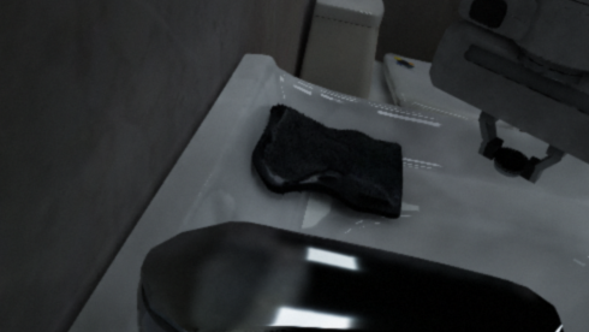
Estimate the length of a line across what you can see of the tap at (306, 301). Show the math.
Real span ≈ 11.4 cm
Edge pixels: (137, 301), (546, 301)
Apparent span = 546 - 137 = 409 px
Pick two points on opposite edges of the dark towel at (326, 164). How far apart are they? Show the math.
Real span ≈ 14.1 cm
Edge pixels: (258, 141), (402, 190)
Apparent span = √((402 - 258)² + (190 - 141)²) = 152 px
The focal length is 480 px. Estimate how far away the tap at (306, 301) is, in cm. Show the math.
Depth = focal length · real span / apparent span = 480 · 11.4 / 409 = 13.4 cm
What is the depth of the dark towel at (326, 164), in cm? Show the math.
Depth = focal length · real span / apparent span = 480 · 14.1 / 152 = 44.5 cm
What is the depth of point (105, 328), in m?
0.235
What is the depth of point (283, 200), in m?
0.432
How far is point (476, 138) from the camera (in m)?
0.542
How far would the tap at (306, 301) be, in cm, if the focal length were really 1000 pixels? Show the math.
Depth = focal length · real span / apparent span = 1000 · 11.4 / 409 = 27.9 cm
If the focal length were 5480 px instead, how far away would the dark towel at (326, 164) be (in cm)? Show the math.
Depth = focal length · real span / apparent span = 5480 · 14.1 / 152 = 508.3 cm
